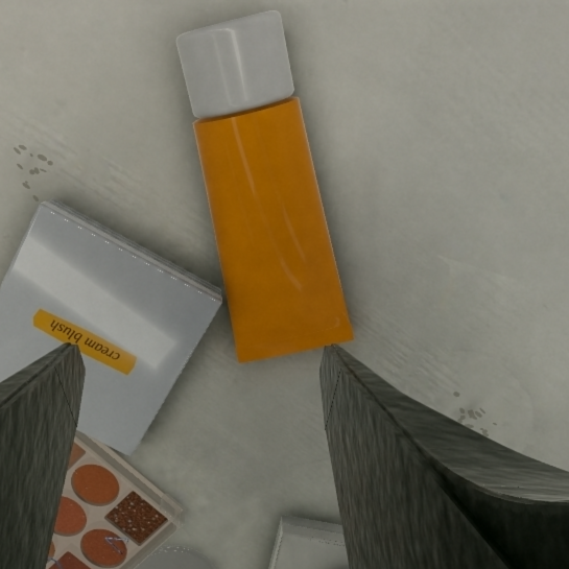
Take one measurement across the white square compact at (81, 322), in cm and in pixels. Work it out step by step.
True size ≈ 7.1 cm
Edges: (2, 282), (180, 372)
Size in pixels = √((180 − 2)² + (372 − 282)²) = 199 px
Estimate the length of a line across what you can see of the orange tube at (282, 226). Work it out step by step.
True size ≈ 3.8 cm
Edges: (216, 241), (325, 217)
Size in pixels = √((325 − 216)² + (241 − 217)²) = 112 px
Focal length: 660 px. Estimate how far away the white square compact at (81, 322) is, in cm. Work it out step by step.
Distance = focal length × true size / size in pixels = 660 × 7.1 / 199 = 23.5 cm
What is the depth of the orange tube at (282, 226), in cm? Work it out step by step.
Distance = focal length × true size / size in pixels = 660 × 3.8 / 112 = 22.4 cm
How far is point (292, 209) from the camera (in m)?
0.22
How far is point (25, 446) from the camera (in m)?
0.11
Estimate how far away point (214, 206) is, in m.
0.22
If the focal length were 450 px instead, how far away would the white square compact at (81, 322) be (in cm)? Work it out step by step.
Distance = focal length × true size / size in pixels = 450 × 7.1 / 199 = 16.1 cm
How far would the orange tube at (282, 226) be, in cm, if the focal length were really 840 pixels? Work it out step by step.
Distance = focal length × true size / size in pixels = 840 × 3.8 / 112 = 28.5 cm
